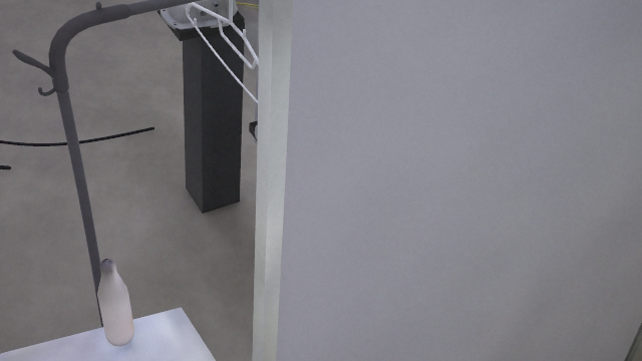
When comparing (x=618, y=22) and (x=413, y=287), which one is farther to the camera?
(x=413, y=287)

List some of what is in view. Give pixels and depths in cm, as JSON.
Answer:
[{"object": "dark clothes rack", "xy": [56, 69], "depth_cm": 147.2}, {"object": "bottle", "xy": [111, 315], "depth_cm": 173.1}, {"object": "hanger", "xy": [215, 15], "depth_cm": 167.6}]

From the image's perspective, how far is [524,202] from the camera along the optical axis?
1.77 metres

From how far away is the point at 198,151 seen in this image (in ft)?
10.08

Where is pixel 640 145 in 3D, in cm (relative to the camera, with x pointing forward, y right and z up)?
(189.6, 63.6, 6.9)

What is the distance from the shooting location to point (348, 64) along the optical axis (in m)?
1.29

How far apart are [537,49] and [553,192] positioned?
0.40 m

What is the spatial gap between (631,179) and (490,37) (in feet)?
2.32

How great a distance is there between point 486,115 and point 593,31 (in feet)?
0.75

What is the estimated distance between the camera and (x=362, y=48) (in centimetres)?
128.6

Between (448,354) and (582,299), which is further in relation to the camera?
(582,299)

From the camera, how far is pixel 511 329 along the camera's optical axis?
82.18 inches

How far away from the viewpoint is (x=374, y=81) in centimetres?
133.8

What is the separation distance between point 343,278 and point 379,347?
0.872ft

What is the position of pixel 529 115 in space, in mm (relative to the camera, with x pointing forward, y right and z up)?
(1604, 351, 109)

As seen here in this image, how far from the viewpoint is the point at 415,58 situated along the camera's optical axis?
1.36 m

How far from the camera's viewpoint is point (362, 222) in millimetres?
1521

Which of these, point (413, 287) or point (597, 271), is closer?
point (413, 287)
